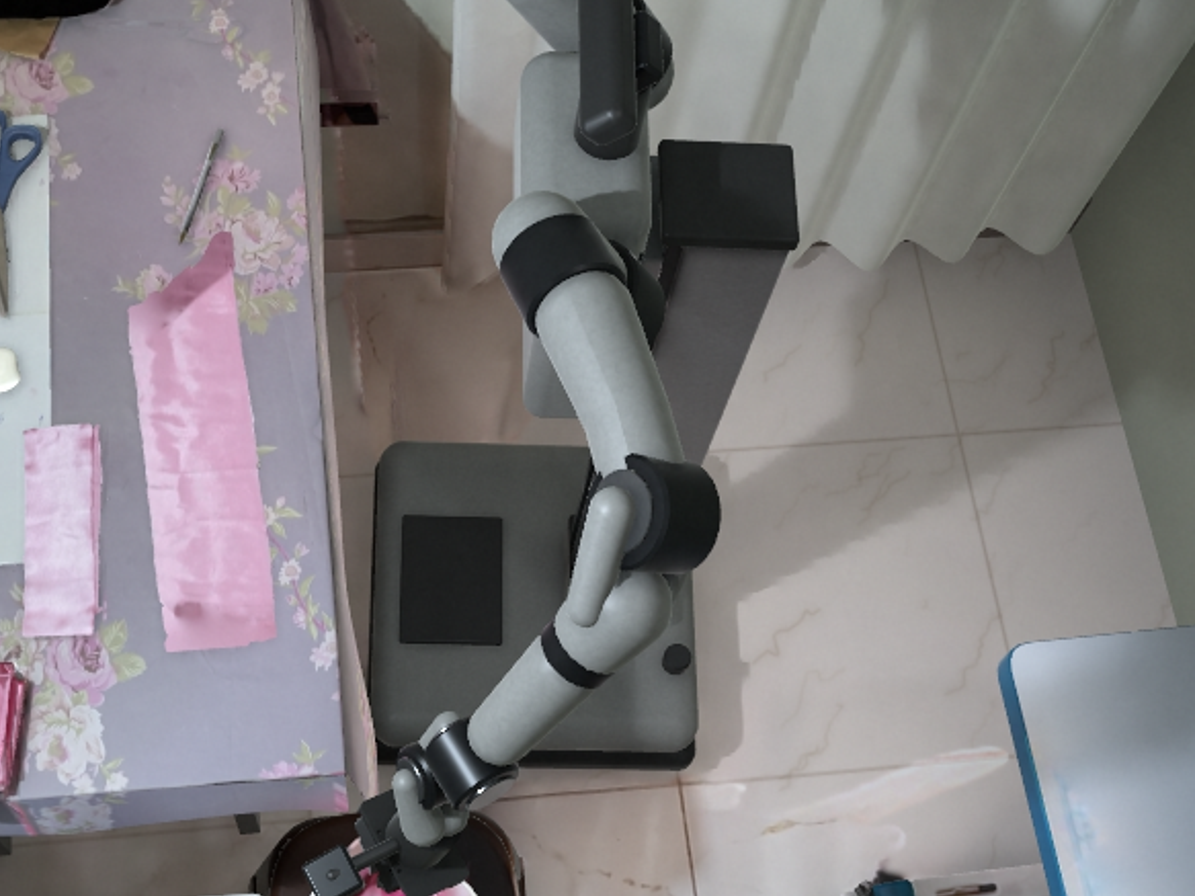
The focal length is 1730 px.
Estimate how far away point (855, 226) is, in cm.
289.2
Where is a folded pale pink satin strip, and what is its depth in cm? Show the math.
Position in the image: (50, 503)
Edges: (24, 531), (97, 531)
Size in pixels = 97 - 24 = 73 px
True size: about 7.1 cm
Depth = focal length * true size / size in pixels = 1730 * 7.1 / 73 = 168.3 cm
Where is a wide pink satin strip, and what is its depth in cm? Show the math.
Position in the image: (183, 417)
Edges: (143, 449), (253, 436)
Size in pixels = sqrt((253 - 143)^2 + (449 - 436)^2) = 111 px
True size: about 11.1 cm
Depth = focal length * true size / size in pixels = 1730 * 11.1 / 111 = 173.0 cm
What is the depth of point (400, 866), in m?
1.537
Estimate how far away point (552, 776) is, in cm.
262.9
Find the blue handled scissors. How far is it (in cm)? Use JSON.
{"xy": [5, 179], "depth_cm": 185.5}
